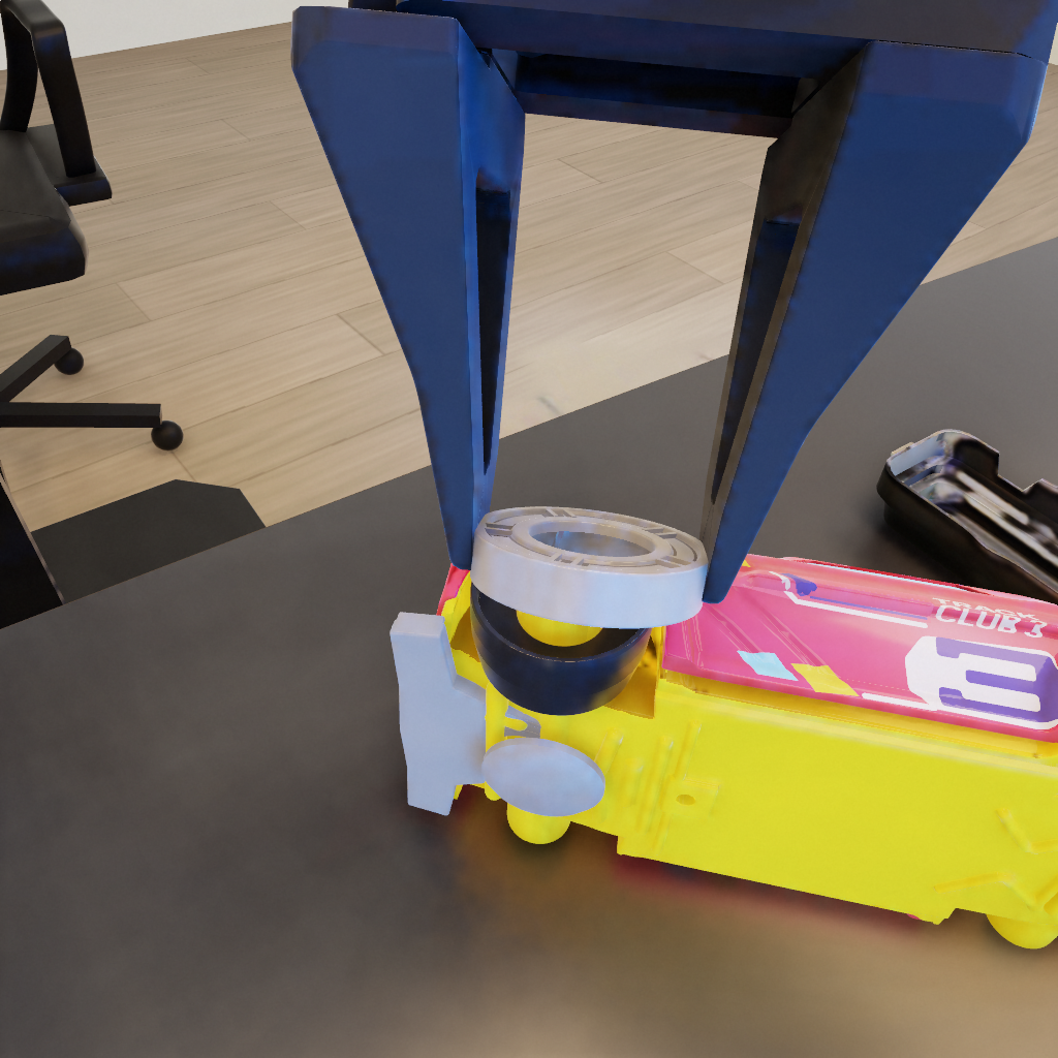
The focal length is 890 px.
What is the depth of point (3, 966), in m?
0.240
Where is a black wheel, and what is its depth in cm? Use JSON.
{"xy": [501, 645], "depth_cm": 19.2}
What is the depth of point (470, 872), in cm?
26.4
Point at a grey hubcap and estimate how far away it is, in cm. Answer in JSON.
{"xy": [584, 572], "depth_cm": 12.6}
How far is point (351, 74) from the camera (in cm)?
10.0
